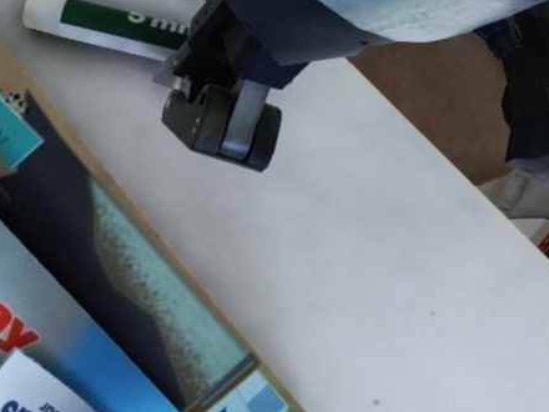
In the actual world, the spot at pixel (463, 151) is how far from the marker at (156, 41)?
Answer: 117.5 centimetres.
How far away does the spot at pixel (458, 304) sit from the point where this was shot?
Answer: 43.3 centimetres.
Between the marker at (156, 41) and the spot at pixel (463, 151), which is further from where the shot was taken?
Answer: The spot at pixel (463, 151).
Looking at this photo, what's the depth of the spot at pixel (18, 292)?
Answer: 36.5 centimetres.
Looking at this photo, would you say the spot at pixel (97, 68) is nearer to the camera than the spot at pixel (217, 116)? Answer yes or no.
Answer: No.
